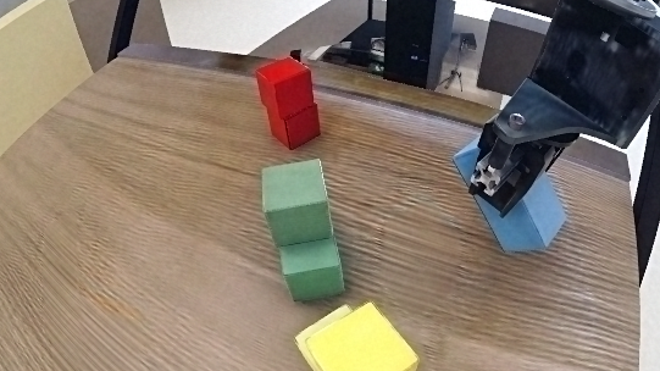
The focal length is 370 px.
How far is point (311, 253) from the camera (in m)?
0.177
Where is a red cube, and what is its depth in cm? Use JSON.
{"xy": [277, 83], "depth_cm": 22.4}
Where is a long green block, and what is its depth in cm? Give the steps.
Position in the image: (312, 269)
Edges: (281, 272), (340, 259)
Apparent span = sqrt((340 - 281)^2 + (272 - 259)^2) = 60 px
Actual span: about 2.9 cm
Distance = focal length * actual span / apparent span = 370 * 2.9 / 60 = 17.9 cm
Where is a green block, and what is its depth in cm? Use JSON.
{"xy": [284, 192], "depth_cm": 16.3}
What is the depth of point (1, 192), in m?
0.227
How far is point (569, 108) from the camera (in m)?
0.119
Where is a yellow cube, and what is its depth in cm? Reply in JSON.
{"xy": [356, 341], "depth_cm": 11.9}
